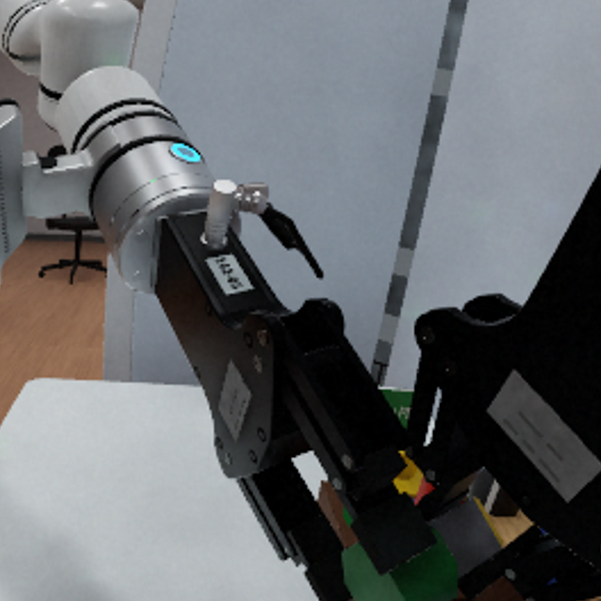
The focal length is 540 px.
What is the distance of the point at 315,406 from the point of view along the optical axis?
13.6cm

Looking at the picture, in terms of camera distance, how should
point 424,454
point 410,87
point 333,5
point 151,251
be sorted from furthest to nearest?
point 410,87 > point 333,5 > point 151,251 > point 424,454

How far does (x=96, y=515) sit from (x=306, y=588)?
0.205m

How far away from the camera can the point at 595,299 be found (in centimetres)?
9.4

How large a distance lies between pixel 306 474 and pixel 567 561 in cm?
48.3

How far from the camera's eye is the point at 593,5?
518 millimetres

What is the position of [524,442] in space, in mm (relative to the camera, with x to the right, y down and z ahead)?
(52, 32, 115)

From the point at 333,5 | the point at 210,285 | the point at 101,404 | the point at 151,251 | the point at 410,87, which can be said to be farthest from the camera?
the point at 410,87

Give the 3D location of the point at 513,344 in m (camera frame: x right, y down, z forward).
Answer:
(0.047, 0.009, 0.114)

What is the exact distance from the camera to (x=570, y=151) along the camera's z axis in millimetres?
553

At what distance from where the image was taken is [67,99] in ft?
0.857

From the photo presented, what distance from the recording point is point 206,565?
40.3 centimetres

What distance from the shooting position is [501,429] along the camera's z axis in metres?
0.120

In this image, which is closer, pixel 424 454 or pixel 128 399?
pixel 424 454

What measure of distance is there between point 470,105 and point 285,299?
432mm

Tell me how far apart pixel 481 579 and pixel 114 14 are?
335 mm

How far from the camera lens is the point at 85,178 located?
8.83 inches

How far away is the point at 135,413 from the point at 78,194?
47.4cm

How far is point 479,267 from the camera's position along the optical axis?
2.355ft

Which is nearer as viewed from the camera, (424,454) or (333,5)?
(424,454)

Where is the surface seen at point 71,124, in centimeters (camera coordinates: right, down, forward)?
(-11.5, -9.4, 25.1)

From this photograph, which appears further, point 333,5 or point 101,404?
point 333,5

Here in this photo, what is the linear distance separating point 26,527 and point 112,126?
1.184 ft
